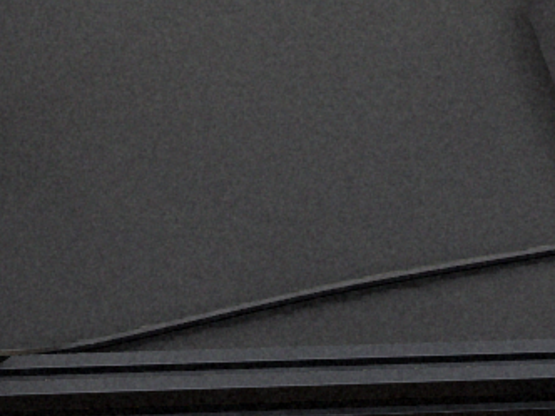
[INFO] the black cable at x=440, y=268 observed depth: 106.6cm
[INFO] point x=238, y=202 depth estimate: 112.5cm
[INFO] distance the black cable at x=440, y=268 to point x=238, y=202: 12.8cm
[INFO] distance point x=218, y=5 to point x=520, y=233: 30.5cm
[INFO] point x=520, y=233 distance from lens: 110.8cm
[INFO] depth reading for point x=102, y=323: 103.2cm
[INFO] point x=500, y=403 camera range: 98.1cm
